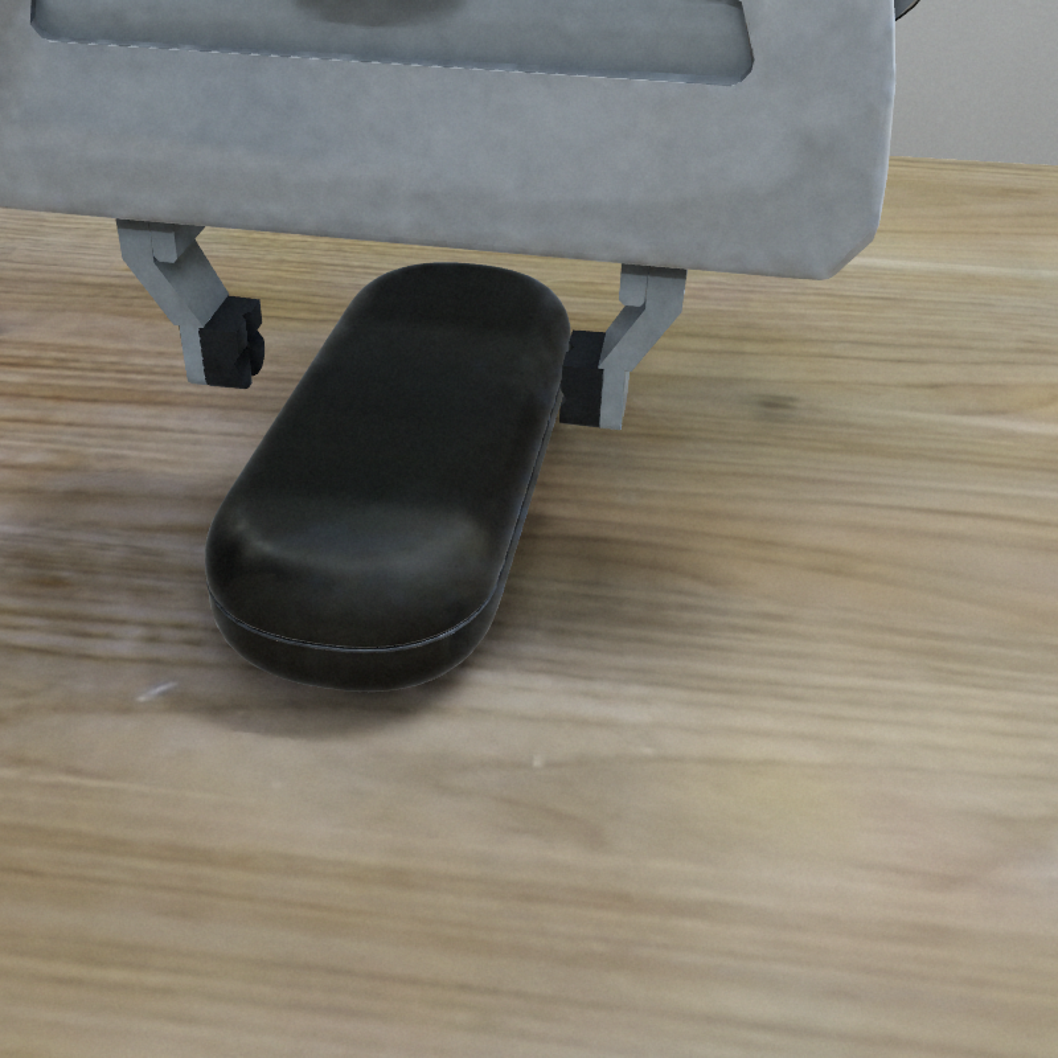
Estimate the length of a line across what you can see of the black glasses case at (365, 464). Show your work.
Actual span ≈ 6.3 cm
Edges: (265, 434), (527, 514)
Span in pixels = sqrt((527 - 265)^2 + (514 - 434)^2) = 274 px
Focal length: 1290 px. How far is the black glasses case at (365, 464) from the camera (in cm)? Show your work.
Depth = focal length * actual span / span in pixels = 1290 * 6.3 / 274 = 29.7 cm
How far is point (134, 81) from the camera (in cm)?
26.3
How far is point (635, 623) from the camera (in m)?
0.294
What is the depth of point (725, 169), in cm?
24.9
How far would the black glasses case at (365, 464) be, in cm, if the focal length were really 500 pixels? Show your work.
Depth = focal length * actual span / span in pixels = 500 * 6.3 / 274 = 11.5 cm
